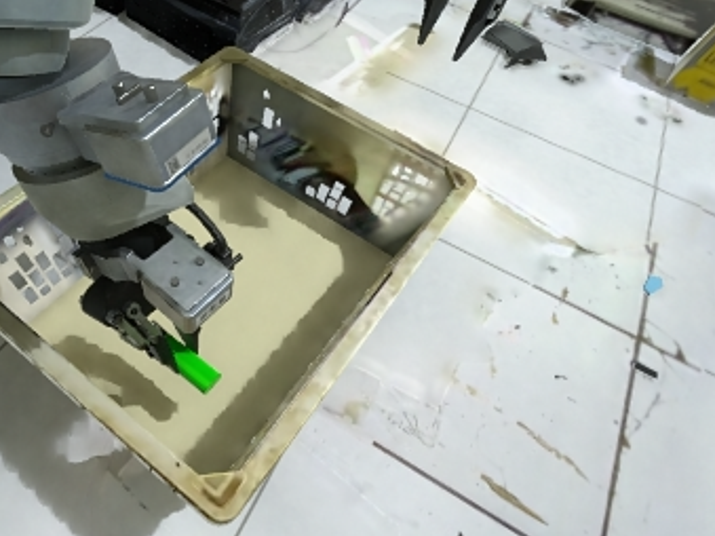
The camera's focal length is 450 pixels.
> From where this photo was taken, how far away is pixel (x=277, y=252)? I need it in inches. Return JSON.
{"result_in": 21.8}
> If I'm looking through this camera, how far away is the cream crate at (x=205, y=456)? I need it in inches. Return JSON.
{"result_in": 15.4}
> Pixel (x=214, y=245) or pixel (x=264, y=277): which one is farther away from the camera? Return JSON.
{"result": "pixel (x=264, y=277)"}
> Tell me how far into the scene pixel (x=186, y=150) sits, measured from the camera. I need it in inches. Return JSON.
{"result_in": 7.2}
